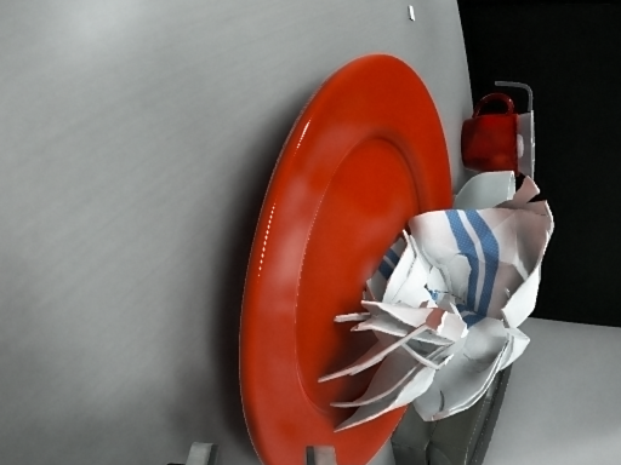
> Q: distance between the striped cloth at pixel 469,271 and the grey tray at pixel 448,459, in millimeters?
267
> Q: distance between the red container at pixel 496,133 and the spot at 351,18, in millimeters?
310
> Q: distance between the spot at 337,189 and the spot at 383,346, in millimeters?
86
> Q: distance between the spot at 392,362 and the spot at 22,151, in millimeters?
237
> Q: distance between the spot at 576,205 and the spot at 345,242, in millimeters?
616
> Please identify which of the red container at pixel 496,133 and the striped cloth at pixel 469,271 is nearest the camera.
striped cloth
